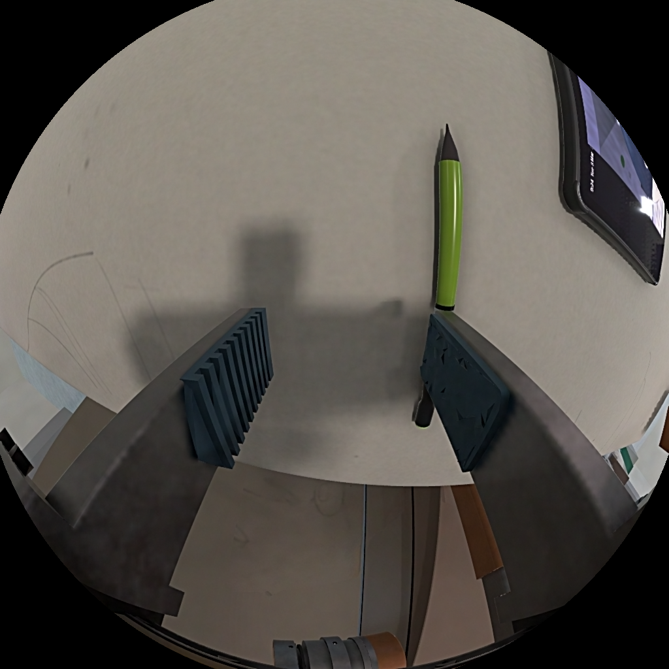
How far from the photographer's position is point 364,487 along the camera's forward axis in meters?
1.108

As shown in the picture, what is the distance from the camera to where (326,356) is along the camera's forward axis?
116mm

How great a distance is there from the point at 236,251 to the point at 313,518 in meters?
1.221

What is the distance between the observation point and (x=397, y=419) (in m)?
0.132

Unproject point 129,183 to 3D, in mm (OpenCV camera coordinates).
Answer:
(-110, -81, 80)

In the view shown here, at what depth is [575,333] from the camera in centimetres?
10.5

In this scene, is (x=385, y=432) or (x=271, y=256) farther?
(x=385, y=432)

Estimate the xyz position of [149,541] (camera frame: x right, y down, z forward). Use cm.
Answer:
(-2.7, 3.0, 1.9)

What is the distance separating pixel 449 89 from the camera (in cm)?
6.1

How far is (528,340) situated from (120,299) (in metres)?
0.241

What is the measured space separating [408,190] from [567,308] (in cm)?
11.9

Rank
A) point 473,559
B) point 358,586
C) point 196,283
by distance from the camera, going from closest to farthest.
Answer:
point 196,283, point 473,559, point 358,586

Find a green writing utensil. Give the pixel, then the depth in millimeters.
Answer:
(448, 169), 73 millimeters

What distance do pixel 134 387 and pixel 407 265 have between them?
0.193 meters

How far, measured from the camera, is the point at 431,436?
0.451 feet

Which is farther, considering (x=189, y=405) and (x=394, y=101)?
(x=394, y=101)

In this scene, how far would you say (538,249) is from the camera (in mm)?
89

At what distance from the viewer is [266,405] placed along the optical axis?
0.131 m
